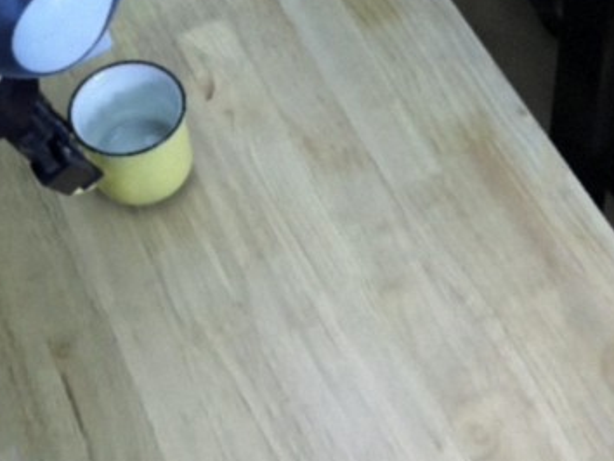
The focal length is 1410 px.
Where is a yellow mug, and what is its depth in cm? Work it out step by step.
Location: (151, 156)
Edges: (122, 60), (137, 204)
Size in the image = √((137 − 122)² + (204 − 60)²) = 145 px
Real size ≈ 11.9 cm
Depth = focal length × real size ÷ size in the image = 1410 × 11.9 ÷ 145 = 115.7 cm
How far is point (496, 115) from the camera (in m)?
1.185
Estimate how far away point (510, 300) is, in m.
1.082
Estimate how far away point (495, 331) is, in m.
1.069
